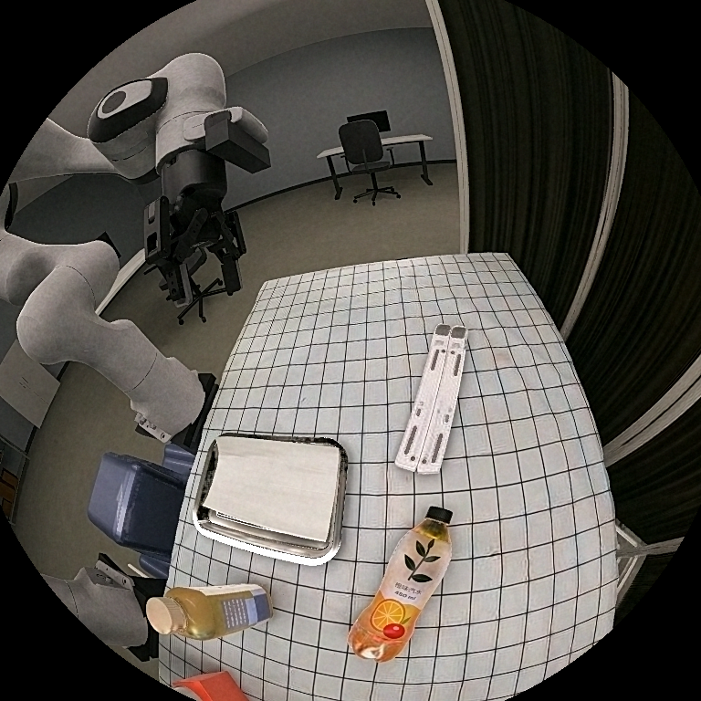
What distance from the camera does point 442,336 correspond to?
17.63 inches

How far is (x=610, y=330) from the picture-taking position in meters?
0.489

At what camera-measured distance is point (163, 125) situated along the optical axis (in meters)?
0.154

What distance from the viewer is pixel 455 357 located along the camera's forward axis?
41.3 centimetres

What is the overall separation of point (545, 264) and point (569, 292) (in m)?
0.136

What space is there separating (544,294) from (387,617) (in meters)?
1.017

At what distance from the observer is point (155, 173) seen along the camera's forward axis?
24.7cm

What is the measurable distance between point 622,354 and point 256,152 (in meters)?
0.860

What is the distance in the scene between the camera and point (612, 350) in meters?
0.474

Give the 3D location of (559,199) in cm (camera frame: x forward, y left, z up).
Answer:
(50.8, -60.9, 44.1)

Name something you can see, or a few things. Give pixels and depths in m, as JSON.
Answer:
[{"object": "white folded laptop stand", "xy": [444, 376], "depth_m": 0.396}, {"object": "metallic tray", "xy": [235, 532], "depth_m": 0.307}, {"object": "orange drink bottle", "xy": [407, 572], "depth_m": 0.197}, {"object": "yellow drink bottle", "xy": [229, 612], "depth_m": 0.158}, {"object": "white sheet", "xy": [308, 472], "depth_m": 0.351}]

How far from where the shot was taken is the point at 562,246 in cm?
60.0

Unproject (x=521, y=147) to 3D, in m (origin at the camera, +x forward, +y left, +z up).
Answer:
(0.477, -0.486, 0.576)

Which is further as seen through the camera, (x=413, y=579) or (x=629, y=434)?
(x=629, y=434)

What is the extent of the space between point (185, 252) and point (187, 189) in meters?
0.071

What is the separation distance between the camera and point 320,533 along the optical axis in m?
0.291

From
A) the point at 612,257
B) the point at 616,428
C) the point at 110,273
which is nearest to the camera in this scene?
the point at 110,273

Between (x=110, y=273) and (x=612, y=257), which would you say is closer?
(x=110, y=273)
